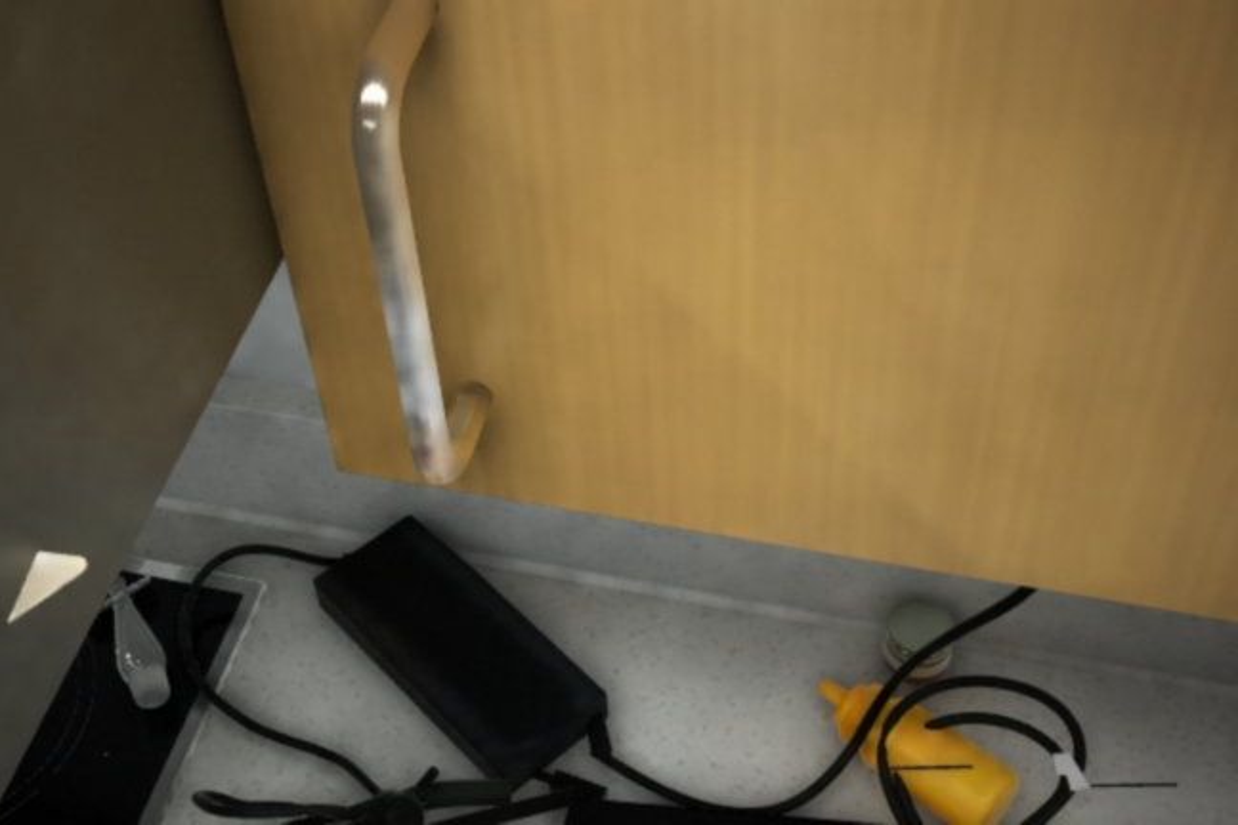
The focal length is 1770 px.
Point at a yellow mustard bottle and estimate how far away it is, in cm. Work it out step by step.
Position in the image: (988, 776)
Edge pixels: (888, 733), (1004, 813)
Size in the image = √((1004 − 888)² + (813 − 733)²) = 141 px
Real size ≈ 6.8 cm
Depth = focal length × real size ÷ size in the image = 1770 × 6.8 ÷ 141 = 85.4 cm
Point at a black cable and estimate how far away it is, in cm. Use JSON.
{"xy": [228, 711], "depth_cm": 95.4}
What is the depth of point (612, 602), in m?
0.993
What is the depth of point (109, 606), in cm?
101.7
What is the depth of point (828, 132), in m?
0.305
